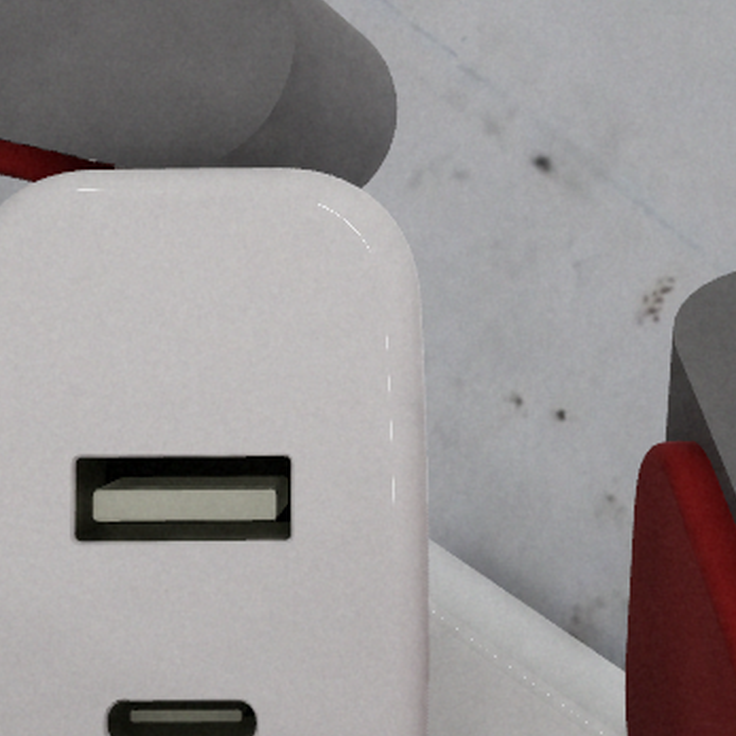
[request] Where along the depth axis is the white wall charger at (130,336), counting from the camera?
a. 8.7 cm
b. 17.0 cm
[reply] a. 8.7 cm
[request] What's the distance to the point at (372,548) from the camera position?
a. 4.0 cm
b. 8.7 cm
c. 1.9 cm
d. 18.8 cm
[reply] b. 8.7 cm
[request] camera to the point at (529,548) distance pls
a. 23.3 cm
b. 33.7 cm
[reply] a. 23.3 cm
